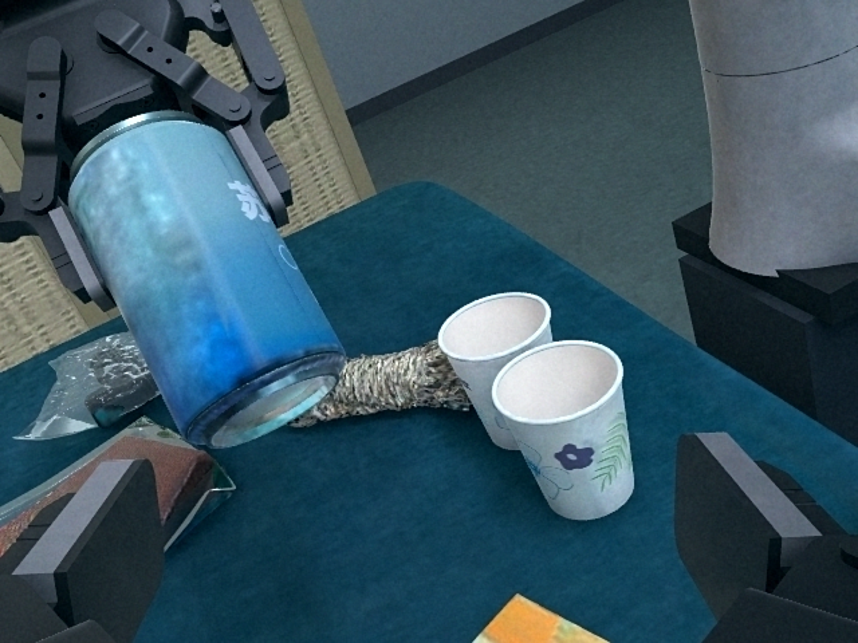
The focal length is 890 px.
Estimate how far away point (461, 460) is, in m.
0.585
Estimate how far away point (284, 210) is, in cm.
33.7
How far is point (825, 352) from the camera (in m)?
0.609
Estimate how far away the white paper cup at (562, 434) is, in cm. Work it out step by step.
True size ~ 10.1 cm
Endpoints: (553, 342), (571, 519)
Size in pixels = sqrt((571 - 553)**2 + (519 - 342)**2) = 178 px
Depth = focal length * true size / size in pixels = 890 * 10.1 / 178 = 50.5 cm
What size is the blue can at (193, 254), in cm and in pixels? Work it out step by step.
True size ~ 12.6 cm
Endpoints: (126, 119), (280, 427)
Size in pixels = sqrt((280 - 126)**2 + (427 - 119)**2) = 344 px
